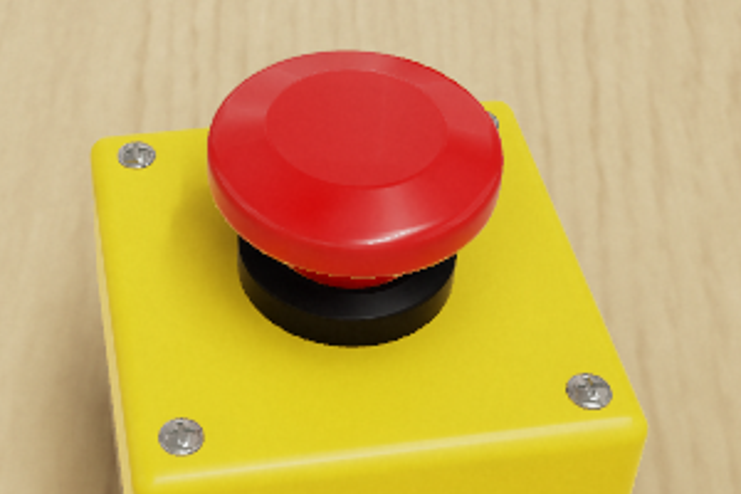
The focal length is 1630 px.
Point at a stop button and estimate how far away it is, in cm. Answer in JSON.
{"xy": [381, 327], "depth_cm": 21.8}
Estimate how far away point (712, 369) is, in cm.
29.2
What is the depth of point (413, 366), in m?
0.218
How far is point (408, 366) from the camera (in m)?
0.218
